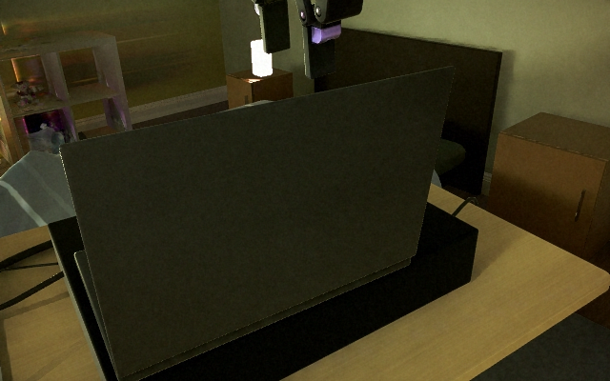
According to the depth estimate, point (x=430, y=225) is 68.3 cm from the camera.
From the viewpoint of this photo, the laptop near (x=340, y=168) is 45.1 cm away.
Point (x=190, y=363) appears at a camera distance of 48.0 cm.
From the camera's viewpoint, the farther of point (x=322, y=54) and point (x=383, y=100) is point (x=383, y=100).
